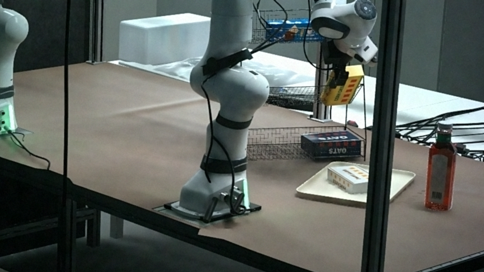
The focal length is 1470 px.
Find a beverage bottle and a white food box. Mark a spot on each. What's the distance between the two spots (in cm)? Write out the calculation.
Beverage bottle: at (440, 165), depth ≈ 401.7 cm
White food box: at (338, 176), depth ≈ 422.5 cm
Difference in the image plane ≈ 26.0 cm
Depth difference = 422.5 - 401.7 = 20.8 cm
Distance = √(difference in the image plane² + depth difference²) = √(26.0² + 20.8²) = 33.3 cm
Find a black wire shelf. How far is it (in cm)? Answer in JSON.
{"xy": [345, 129], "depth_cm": 467.4}
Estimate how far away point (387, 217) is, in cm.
340.9
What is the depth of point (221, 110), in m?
3.862
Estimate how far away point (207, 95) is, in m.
3.795
